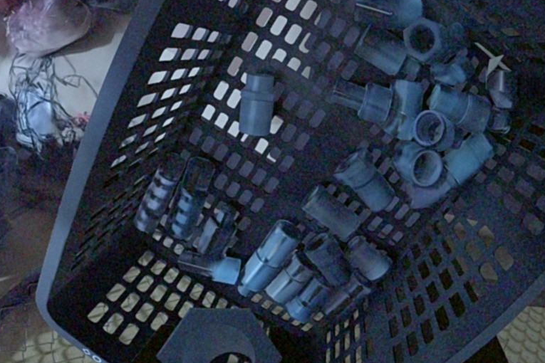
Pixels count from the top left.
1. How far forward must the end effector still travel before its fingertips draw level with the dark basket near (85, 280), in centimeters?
18.3 centimeters
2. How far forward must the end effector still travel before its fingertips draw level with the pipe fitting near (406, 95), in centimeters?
20.2 centimeters
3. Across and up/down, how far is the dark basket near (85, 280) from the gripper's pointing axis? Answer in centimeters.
Left 15.0 centimeters and down 14.8 centimeters
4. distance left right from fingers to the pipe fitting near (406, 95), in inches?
Right 6.2 inches
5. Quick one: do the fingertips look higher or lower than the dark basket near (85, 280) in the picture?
Lower
